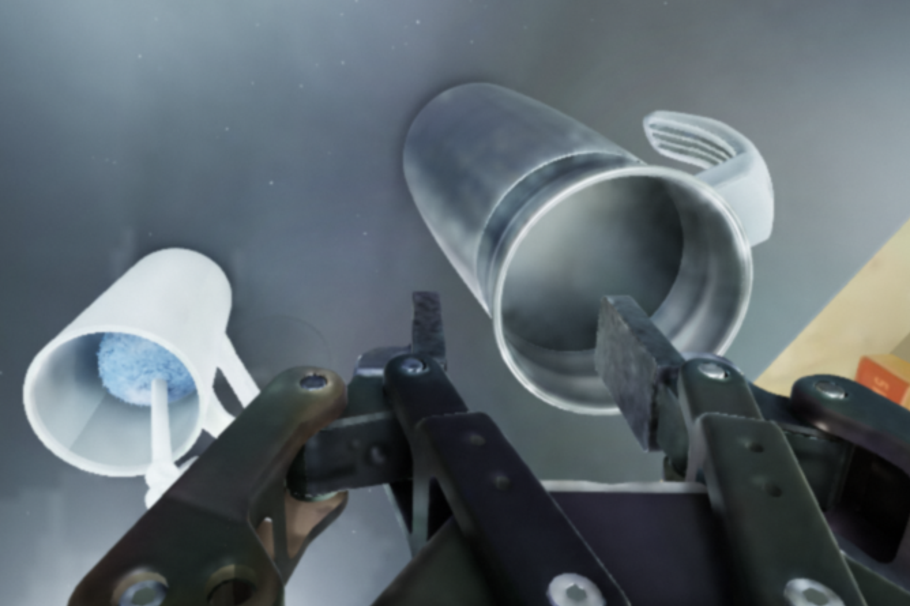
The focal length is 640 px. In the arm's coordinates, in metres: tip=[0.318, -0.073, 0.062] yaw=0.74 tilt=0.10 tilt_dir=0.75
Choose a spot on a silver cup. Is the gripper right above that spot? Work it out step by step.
Silver cup: pixel (549, 213)
Where the gripper would land: (495, 288)
Gap right in the picture ~ 0.078 m
Gap up in the picture ~ -0.029 m, after correcting for the viewing angle (in raw pixels, the point is above the landing spot)
Picture right, in the arm's axes = (cos(yaw), sin(yaw)) = (cos(0.74), sin(0.74)) = (0.738, 0.674)
Picture up, in the arm's axes = (-sin(yaw), cos(yaw)) = (-0.674, 0.738)
Move = gap right * picture right + gap up * picture up = 0.078 * (0.738, 0.674) + (-0.029) * (-0.674, 0.738) = (0.077, 0.031) m
Goal = tip + move = (0.318, -0.073) + (0.077, 0.031) = (0.395, -0.042) m
Distance to move = sqrt(0.077**2 + 0.031**2) = 0.083 m
Lined up (within 0.02 m)? 0.083 >= 0.02, so no
